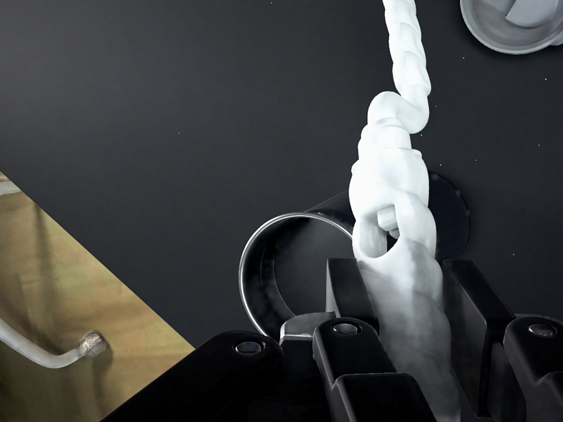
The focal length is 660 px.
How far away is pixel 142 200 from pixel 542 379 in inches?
24.54

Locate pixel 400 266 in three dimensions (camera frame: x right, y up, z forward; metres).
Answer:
(0.028, -0.013, 0.154)

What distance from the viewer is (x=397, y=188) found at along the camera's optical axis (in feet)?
0.542

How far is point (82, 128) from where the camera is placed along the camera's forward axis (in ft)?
2.355

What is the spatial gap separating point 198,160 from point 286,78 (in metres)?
0.124

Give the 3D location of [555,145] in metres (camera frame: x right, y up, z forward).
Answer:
(0.211, 0.050, 0.511)

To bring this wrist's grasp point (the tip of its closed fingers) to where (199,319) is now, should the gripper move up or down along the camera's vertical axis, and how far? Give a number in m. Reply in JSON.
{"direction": "down", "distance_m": 0.090}

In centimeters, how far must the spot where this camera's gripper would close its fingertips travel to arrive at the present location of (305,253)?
30.1

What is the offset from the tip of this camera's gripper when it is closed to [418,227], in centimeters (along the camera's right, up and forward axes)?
(0.4, 1.7, -1.0)

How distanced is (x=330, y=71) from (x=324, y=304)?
0.228 m

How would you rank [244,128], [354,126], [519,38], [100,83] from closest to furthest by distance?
[519,38], [354,126], [244,128], [100,83]

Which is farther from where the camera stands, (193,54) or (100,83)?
(100,83)

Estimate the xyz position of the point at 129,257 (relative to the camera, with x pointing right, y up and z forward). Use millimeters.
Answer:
(-163, -50, 713)

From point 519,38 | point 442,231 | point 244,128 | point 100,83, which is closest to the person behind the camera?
point 442,231

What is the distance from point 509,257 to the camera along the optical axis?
1.765 feet

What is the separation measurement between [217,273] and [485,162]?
0.282 meters

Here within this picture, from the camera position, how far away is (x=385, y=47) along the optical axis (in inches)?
22.02

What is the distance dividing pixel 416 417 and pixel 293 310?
33.2 centimetres

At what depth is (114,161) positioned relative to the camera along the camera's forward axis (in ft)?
2.310

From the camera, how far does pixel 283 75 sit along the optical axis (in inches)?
23.78

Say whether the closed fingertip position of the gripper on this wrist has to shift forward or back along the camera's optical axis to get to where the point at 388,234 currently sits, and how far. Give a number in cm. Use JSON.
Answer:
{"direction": "forward", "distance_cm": 22.3}

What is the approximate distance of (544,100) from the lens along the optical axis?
511 mm

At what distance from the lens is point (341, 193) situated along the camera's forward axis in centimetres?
44.2

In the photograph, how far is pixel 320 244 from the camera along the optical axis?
49.6 centimetres

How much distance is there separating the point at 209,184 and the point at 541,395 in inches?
22.38

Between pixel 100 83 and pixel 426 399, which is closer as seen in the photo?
pixel 426 399
